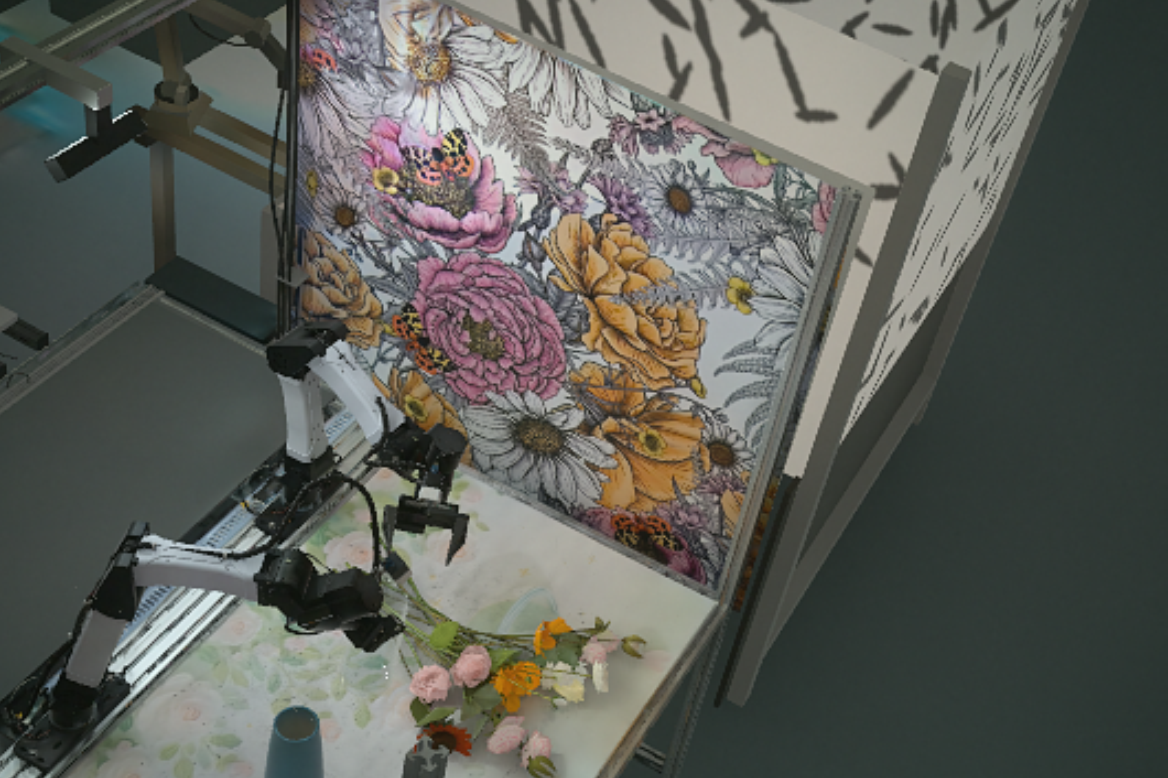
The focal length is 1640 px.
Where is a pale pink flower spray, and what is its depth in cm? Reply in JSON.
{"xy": [538, 759], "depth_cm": 275.1}
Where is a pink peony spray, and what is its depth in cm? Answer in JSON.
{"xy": [474, 664], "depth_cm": 280.4}
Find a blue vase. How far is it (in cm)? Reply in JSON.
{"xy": [289, 732], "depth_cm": 258.0}
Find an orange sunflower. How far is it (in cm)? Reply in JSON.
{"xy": [452, 737], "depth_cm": 276.6}
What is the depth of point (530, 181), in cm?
282.9
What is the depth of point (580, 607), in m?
3.070
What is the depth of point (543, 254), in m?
2.911
